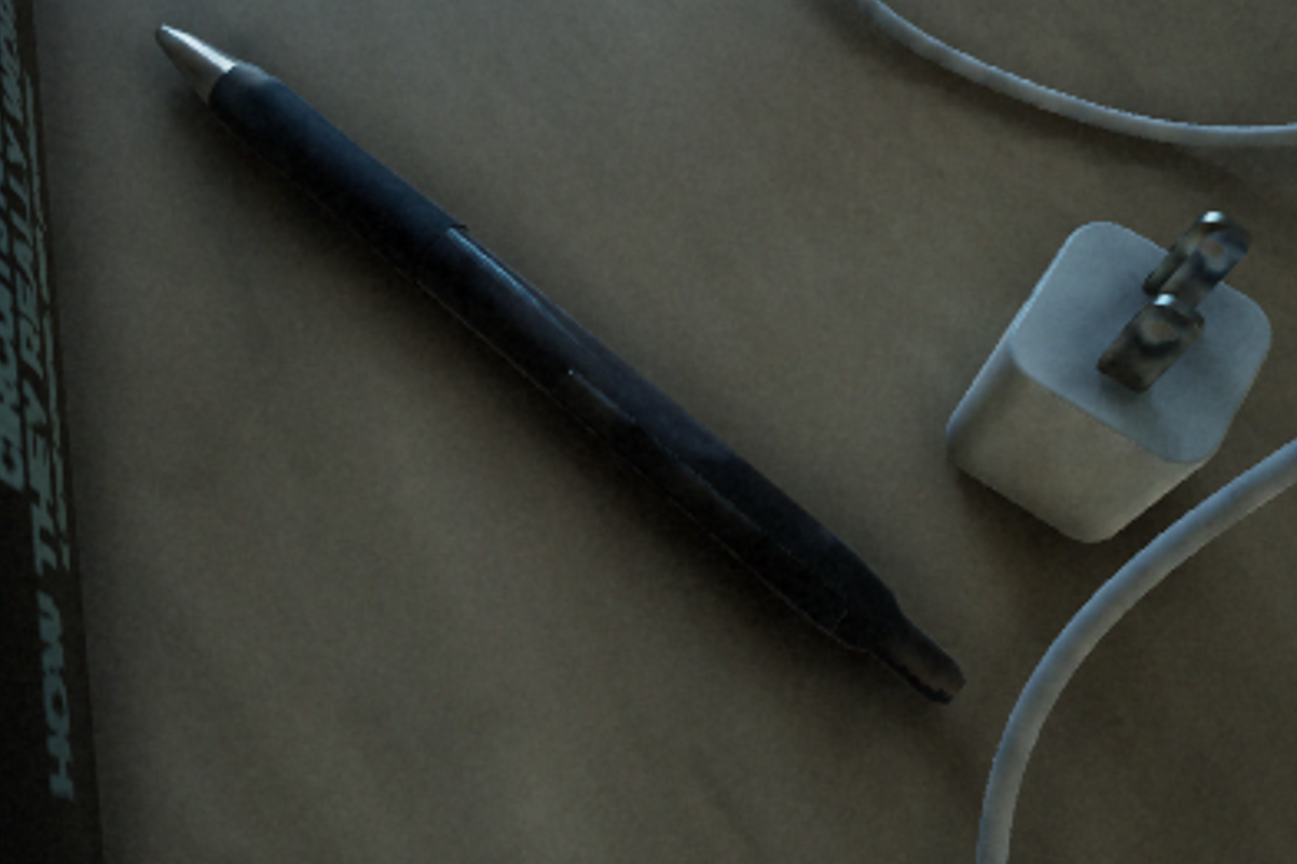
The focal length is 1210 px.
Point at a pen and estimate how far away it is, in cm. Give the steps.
Location: (491, 306)
Edge pixels: (161, 26), (958, 691)
Size in the image = √((958 − 161)² + (691 − 26)²) = 1038 px
True size ≈ 14.4 cm
Depth = focal length × true size ÷ size in the image = 1210 × 14.4 ÷ 1038 = 16.8 cm
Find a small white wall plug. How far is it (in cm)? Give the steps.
Location: (1146, 365)
Edge pixels: (1029, 299), (1227, 429)
Size in the image = √((1227 − 1029)² + (429 − 299)²) = 237 px
True size ≈ 2.6 cm
Depth = focal length × true size ÷ size in the image = 1210 × 2.6 ÷ 237 = 13.3 cm
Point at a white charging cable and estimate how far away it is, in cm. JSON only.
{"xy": [1017, 749], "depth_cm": 11.7}
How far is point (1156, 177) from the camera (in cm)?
18.5
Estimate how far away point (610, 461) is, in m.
0.16
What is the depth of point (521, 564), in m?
0.16
